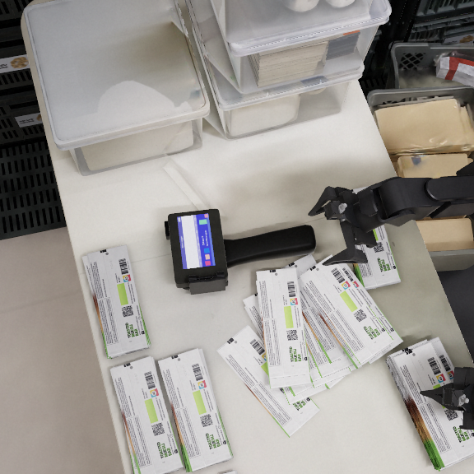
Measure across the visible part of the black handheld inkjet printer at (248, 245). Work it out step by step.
True size ≈ 27.7 cm
Edge pixels: (172, 255), (315, 237)
Size in the image = √((315 - 172)² + (255 - 237)²) = 144 px
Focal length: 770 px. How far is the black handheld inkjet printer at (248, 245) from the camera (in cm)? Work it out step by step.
Depth = focal length · true size / size in the image = 770 · 27.7 / 144 = 148.1 cm
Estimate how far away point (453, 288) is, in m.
2.103
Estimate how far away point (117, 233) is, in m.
1.536
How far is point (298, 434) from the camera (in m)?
1.421
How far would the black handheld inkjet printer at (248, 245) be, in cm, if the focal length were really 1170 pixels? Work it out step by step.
Depth = focal length · true size / size in the image = 1170 · 27.7 / 144 = 225.1 cm
